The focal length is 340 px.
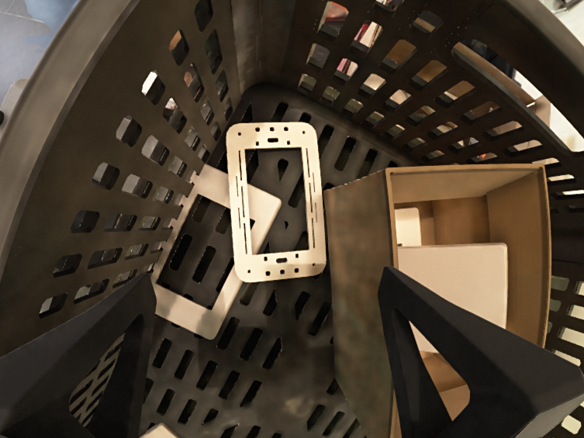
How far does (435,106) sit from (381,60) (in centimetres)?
4.4

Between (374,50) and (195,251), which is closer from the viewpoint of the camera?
(374,50)

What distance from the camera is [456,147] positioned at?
0.221 m

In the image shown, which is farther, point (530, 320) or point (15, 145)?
point (530, 320)

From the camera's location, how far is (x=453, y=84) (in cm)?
15.1

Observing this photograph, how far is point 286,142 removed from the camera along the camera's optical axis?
0.803 ft

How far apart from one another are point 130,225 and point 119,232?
1.5cm

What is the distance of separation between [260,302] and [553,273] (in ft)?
0.816

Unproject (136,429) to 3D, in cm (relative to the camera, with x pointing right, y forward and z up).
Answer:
(-4.8, 8.4, -6.7)

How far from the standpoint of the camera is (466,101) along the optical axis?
0.158 m

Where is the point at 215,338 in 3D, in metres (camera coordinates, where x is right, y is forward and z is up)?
(-0.058, 0.245, -0.093)

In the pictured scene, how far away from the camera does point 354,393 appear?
19.9cm

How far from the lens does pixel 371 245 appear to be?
15.9cm

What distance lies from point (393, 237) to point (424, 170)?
3.2cm

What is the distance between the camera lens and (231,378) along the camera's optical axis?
0.278 m

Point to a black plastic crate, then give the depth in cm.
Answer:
(272,17), 16.0 cm

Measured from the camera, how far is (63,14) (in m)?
0.718
